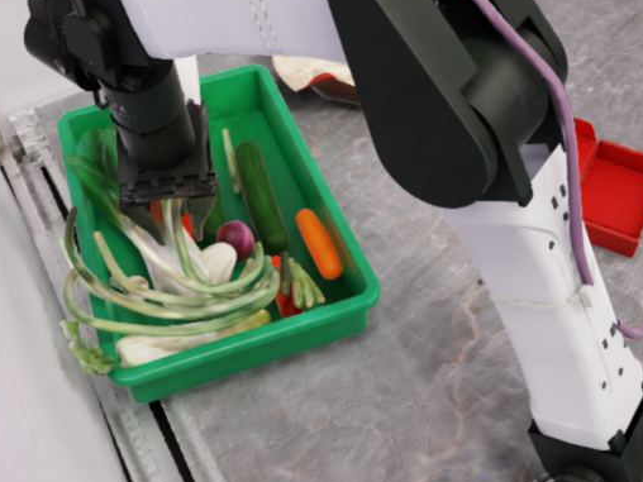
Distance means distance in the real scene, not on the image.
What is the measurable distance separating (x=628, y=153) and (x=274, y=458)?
1.634 feet

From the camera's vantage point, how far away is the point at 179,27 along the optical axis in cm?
45.4

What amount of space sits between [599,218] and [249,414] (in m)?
0.41

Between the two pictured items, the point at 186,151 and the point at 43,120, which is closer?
the point at 186,151

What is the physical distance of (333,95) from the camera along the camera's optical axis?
2.980 feet

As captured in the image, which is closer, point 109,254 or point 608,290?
point 109,254

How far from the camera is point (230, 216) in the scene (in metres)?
0.82

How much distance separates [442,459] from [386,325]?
0.459 ft

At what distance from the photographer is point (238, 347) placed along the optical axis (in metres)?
0.65

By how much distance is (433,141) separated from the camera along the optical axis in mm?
360

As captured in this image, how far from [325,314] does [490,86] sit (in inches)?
13.31

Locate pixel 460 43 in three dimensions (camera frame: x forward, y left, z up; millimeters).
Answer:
(349, -63, 90)

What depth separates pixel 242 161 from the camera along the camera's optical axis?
0.83 meters

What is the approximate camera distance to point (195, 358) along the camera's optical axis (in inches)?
25.11

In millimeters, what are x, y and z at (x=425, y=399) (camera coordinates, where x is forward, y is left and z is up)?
(674, -91, -138)

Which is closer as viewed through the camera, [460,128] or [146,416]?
[460,128]

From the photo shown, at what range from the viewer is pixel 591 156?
835mm
